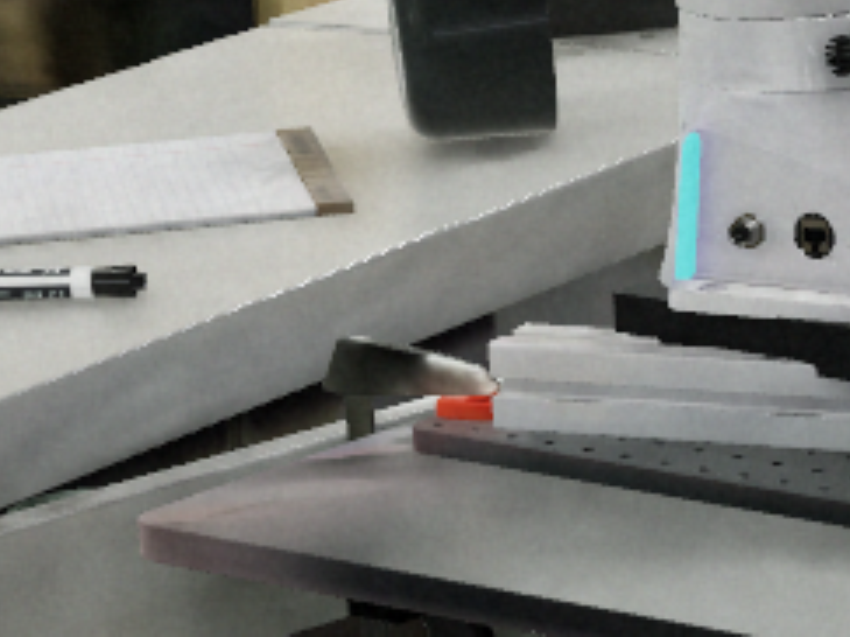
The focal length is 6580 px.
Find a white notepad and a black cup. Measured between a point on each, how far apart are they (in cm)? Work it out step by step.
White notepad: pixel (148, 173), depth ≈ 382.7 cm
Black cup: pixel (466, 47), depth ≈ 382.6 cm
Difference across the image ≈ 19.9 cm
Depth difference = 382.7 - 382.6 = 0.1 cm
Distance = √(difference across the image² + depth difference²) = √(19.9² + 0.1²) = 19.9 cm
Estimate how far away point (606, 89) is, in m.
4.015
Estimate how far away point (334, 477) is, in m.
3.296
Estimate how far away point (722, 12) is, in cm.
326.2
